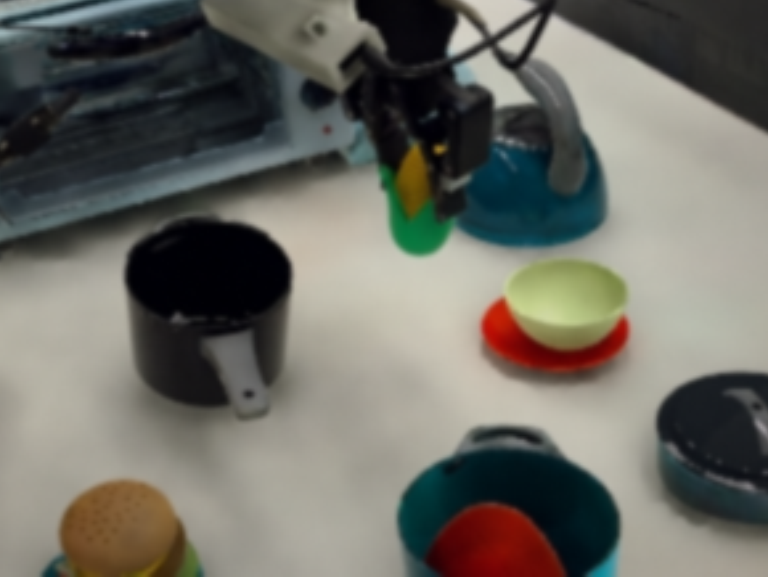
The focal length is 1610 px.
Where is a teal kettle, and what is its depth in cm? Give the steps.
Pixel: (509, 202)
Edges: (517, 246), (574, 102)
Size in the image = sqrt((574 - 517)^2 + (246 - 102)^2) = 155 px
Actual size ≈ 11.8 cm
Depth = focal length * actual size / size in the image = 1610 * 11.8 / 155 = 122.6 cm
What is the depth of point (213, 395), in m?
1.068
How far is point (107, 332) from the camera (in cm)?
118.5
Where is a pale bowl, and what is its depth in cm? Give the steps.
Pixel: (560, 295)
Edges: (505, 304), (626, 304)
Size in the image = 626 - 505 = 121 px
Actual size ≈ 8.0 cm
Depth = focal length * actual size / size in the image = 1610 * 8.0 / 121 = 106.4 cm
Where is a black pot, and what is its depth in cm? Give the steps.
Pixel: (176, 281)
Edges: (199, 407), (213, 214)
Size in the image = sqrt((213 - 199)^2 + (407 - 214)^2) = 194 px
Actual size ≈ 13.7 cm
Depth = focal length * actual size / size in the image = 1610 * 13.7 / 194 = 113.7 cm
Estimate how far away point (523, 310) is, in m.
1.110
